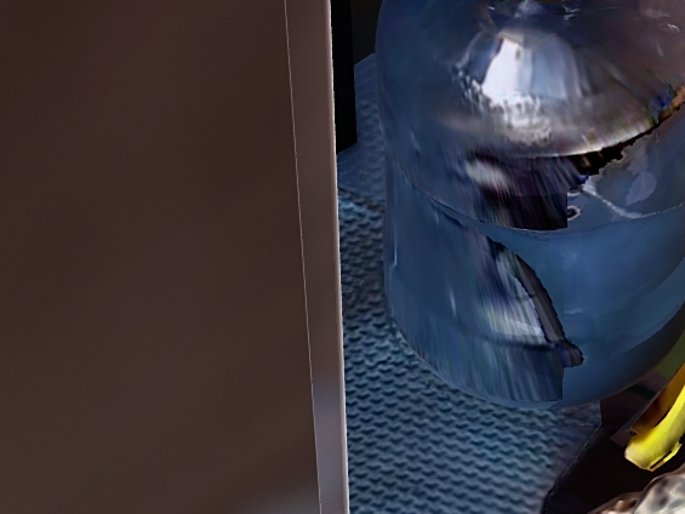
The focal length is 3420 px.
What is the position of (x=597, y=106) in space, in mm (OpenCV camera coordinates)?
(191, -113, 2579)

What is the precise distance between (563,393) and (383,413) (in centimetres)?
15.5

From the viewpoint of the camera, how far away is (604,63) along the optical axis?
2.59 meters

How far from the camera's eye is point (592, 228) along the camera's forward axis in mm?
2661

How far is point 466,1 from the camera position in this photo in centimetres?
261.4

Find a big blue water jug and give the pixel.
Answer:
[531,226]

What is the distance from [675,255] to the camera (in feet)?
9.06

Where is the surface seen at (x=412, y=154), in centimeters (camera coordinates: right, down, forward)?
(5.5, -8.0, 266.0)

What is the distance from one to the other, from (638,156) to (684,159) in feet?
0.22

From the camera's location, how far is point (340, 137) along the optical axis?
3.03m

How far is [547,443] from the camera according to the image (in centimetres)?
282.7

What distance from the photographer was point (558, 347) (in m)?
2.76

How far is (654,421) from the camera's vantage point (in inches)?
105.91

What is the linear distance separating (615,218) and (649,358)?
20.3cm

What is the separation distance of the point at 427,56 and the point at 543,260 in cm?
19.4

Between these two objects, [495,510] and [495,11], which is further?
[495,510]
